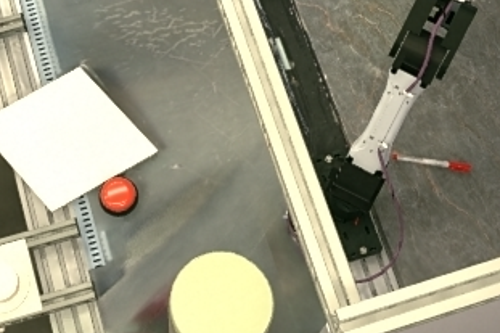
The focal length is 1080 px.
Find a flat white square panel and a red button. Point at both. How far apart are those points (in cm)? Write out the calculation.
Flat white square panel: at (37, 129), depth ≈ 202.2 cm
Red button: at (111, 197), depth ≈ 194.1 cm
Offset across the image ≈ 18.3 cm
Depth offset = 202.2 - 194.1 = 8.1 cm
Distance = √(offset across the image² + depth offset²) = √(18.3² + 8.1²) = 20.0 cm
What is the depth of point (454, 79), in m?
2.05
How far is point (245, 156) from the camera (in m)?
2.00
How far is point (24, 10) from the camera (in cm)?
213.3
